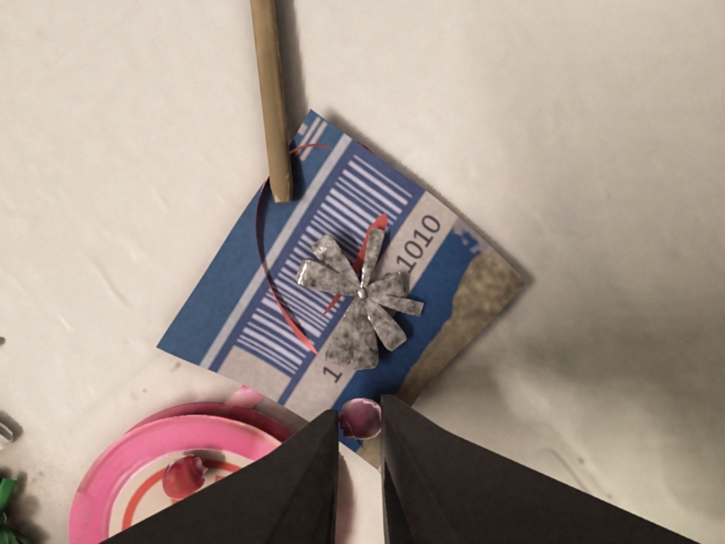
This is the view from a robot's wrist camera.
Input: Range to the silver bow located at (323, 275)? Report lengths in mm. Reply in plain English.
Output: From the lens, the silver bow located at (323, 275) is about 90 millimeters away.
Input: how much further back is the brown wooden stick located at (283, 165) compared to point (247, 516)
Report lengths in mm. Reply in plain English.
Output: From the viewpoint, the brown wooden stick located at (283, 165) is farther than point (247, 516) by approximately 55 millimeters.
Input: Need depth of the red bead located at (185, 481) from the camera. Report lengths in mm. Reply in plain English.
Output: The picture puts the red bead located at (185, 481) at a depth of 88 millimeters.
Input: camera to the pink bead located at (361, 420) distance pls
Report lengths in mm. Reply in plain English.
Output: Measured from the camera, the pink bead located at (361, 420) is 82 millimeters away.
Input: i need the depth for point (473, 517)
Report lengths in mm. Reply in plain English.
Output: In this image, the depth of point (473, 517) is roughly 28 millimeters.
